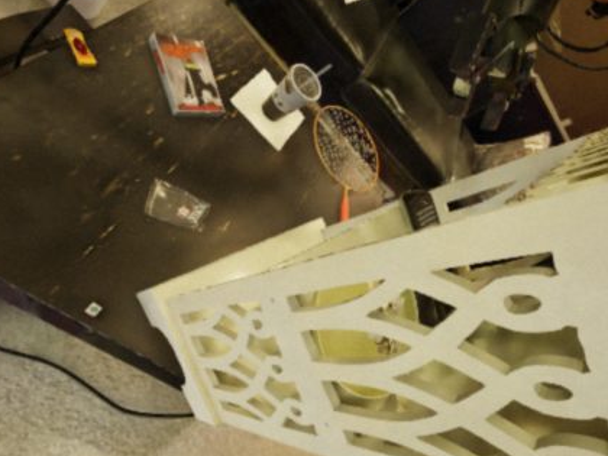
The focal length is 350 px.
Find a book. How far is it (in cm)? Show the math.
Location: (197, 81)
Endpoints: (174, 36), (199, 117)
Span in pixels = √((199 - 174)² + (117 - 36)²) = 85 px
Real span ≈ 17.9 cm
Distance = focal length · real span / span in pixels = 350 · 17.9 / 85 = 73.7 cm
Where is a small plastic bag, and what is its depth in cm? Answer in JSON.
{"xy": [168, 204], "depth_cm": 68.7}
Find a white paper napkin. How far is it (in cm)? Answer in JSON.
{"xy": [251, 109], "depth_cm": 89.6}
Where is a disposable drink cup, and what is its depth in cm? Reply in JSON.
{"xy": [275, 112], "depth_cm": 89.7}
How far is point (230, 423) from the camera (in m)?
0.577
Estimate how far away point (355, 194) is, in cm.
112.0
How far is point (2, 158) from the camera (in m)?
0.541
